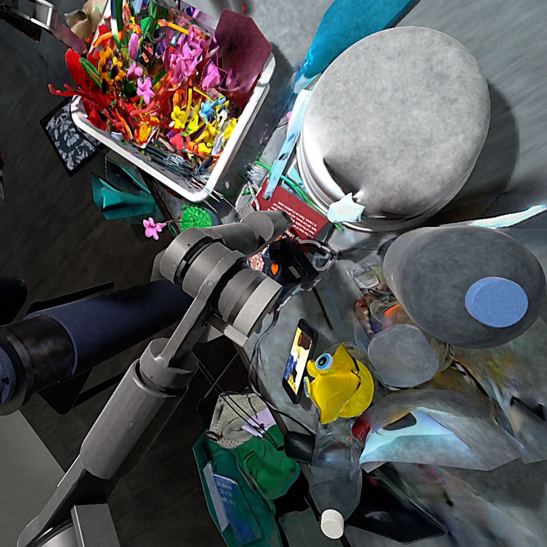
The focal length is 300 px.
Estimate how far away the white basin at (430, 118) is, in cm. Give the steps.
Real size: about 27.3 cm
Opposite edges: (311, 91), (474, 164)
Size in pixels = sqrt((474 - 311)^2 + (164 - 91)^2) = 179 px
Distance = focal length * real size / size in pixels = 300 * 27.3 / 179 = 45.8 cm
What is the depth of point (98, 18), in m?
0.665
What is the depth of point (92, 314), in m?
0.733
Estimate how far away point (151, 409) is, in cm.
26.5
